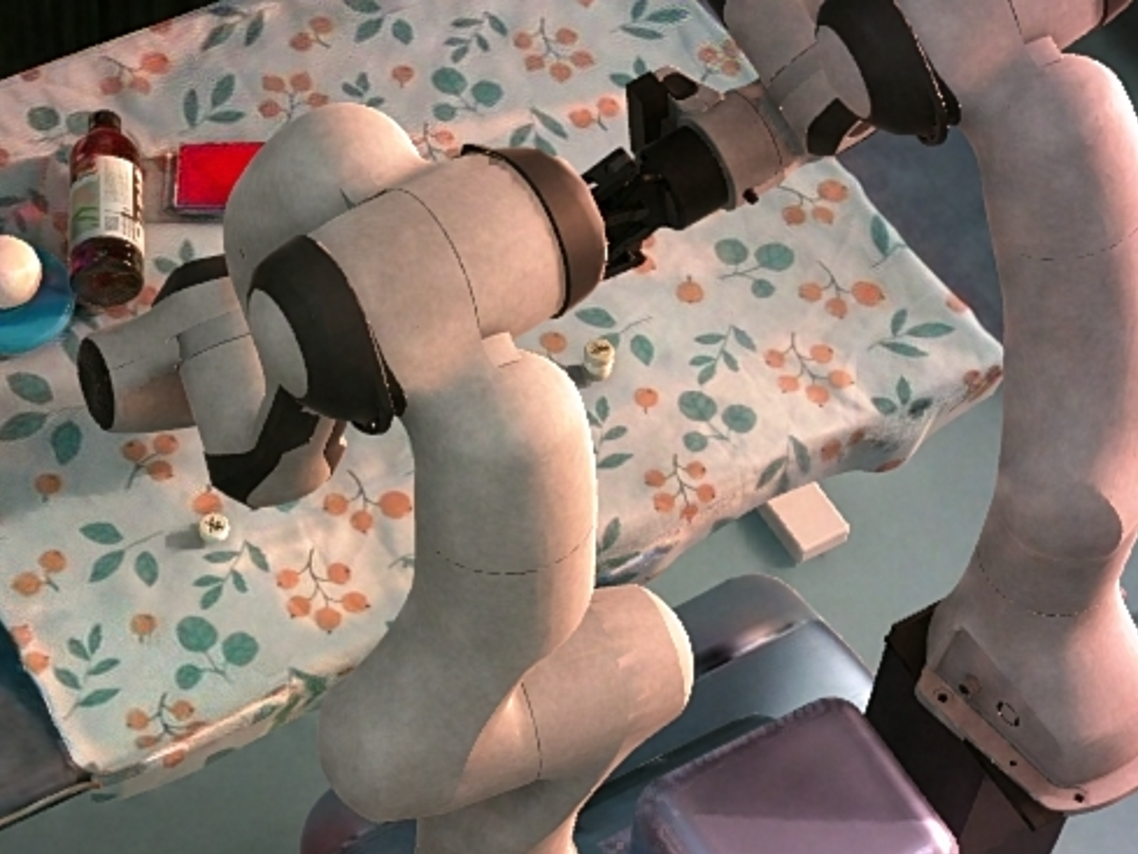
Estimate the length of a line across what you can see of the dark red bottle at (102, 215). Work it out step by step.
Actual size ~ 6.1 cm
Opposite edges: (70, 215), (141, 215)
Apparent size = 141 - 70 = 71 px
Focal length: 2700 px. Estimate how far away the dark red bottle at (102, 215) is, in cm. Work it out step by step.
Distance from the camera = focal length * actual size / apparent size = 2700 * 6.1 / 71 = 232.0 cm
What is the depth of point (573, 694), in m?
1.730
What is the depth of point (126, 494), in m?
2.261
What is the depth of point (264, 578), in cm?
221.8
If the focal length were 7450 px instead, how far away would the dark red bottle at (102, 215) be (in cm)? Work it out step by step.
Distance from the camera = focal length * actual size / apparent size = 7450 * 6.1 / 71 = 640.1 cm
